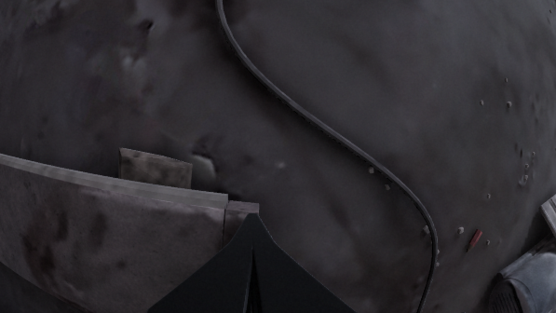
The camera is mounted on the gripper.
Is point <100, 178> on the left or right of the gripper as seen in the photo? left
Horizontal and vertical move so the jaws point at the grey cord at <367, 157>? 2.8 inches right, 0.6 inches up
I wonder which is closer to the gripper fingertips, point <70, 181> or point <190, 176>. point <190, 176>
Give the up/down error between the gripper's forward axis and point <100, 178>, measured in the wrist camera view. 0.6 inches up
